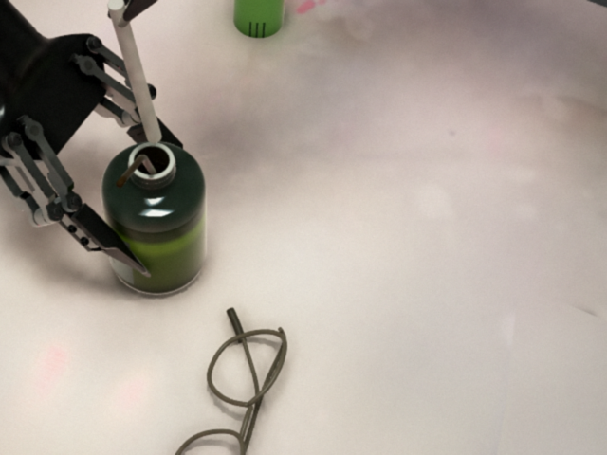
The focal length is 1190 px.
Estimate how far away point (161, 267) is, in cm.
68.4
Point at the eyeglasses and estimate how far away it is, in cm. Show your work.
Position in the image: (283, 336)
Edge pixels: (207, 382), (261, 401)
Size in pixels = sqrt((261 - 207)^2 + (401 - 382)^2) = 57 px
Actual size: about 3.2 cm
Depth = focal length * actual size / size in pixels = 1190 * 3.2 / 57 = 66.8 cm
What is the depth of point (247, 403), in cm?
65.6
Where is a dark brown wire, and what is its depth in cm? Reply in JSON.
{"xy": [128, 173], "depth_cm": 53.8}
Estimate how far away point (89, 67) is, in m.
0.656
